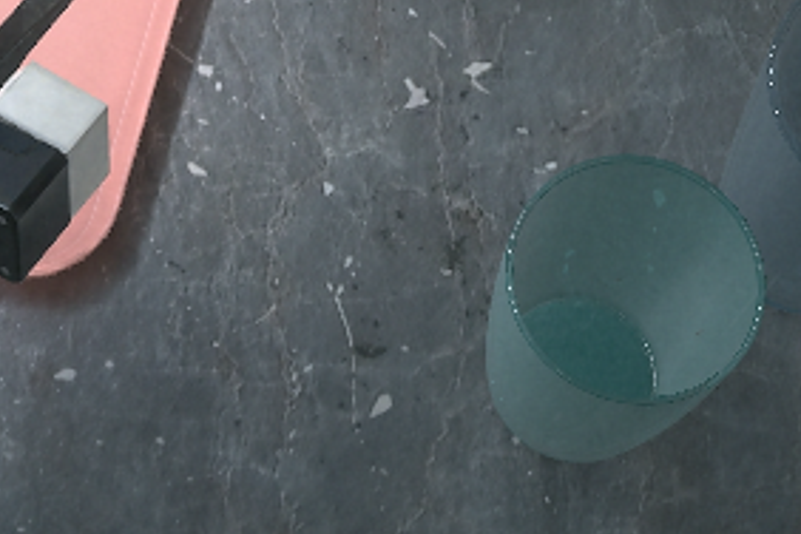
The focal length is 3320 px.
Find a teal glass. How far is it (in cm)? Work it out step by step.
Position in the image: (578, 370)
Opposite edges: (519, 216), (704, 400)
Span in the image = √((704 - 519)² + (400 - 216)²) = 261 px
Actual span ≈ 8.1 cm
Depth = focal length · actual span / span in the image = 3320 · 8.1 / 261 = 103.0 cm
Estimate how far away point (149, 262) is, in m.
1.13
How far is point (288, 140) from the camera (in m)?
1.15
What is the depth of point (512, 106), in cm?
115.7
